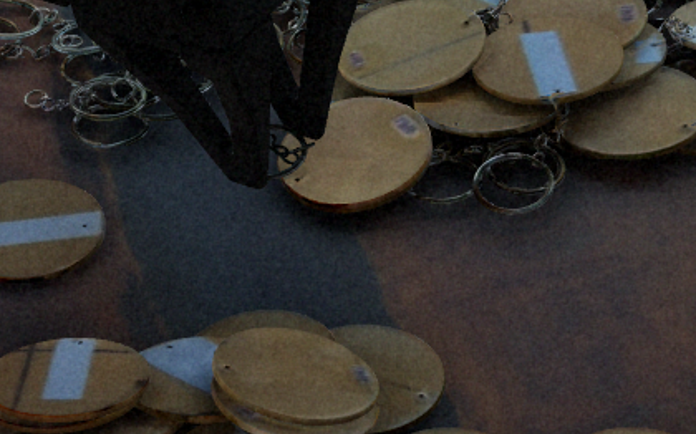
- point <504, 279>–the silver key ring at <300, 159> distance: 7.5 cm
- depth reading for the key tag at <534, 63>: 123.6 cm
- the key tag at <534, 63> to the tan round tag at <15, 242> dist: 18.4 cm
- distance between point <449, 125> and point <617, 361>: 11.8 cm
- the silver key ring at <300, 159> depth (from camera): 117.7 cm
- straight-line distance point <443, 426> to point <211, 242>: 11.6 cm
- depth of the tan round tag at <15, 242>: 119.0 cm
- point <443, 426> range from camera: 112.0 cm
